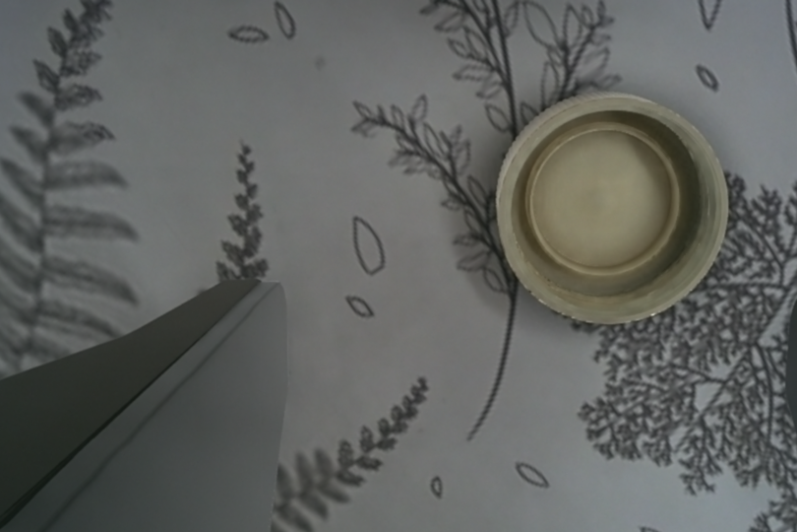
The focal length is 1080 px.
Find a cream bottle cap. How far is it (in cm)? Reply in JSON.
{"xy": [570, 196], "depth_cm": 15.6}
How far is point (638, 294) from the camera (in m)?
0.154
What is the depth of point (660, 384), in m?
0.164
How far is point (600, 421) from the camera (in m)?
0.166
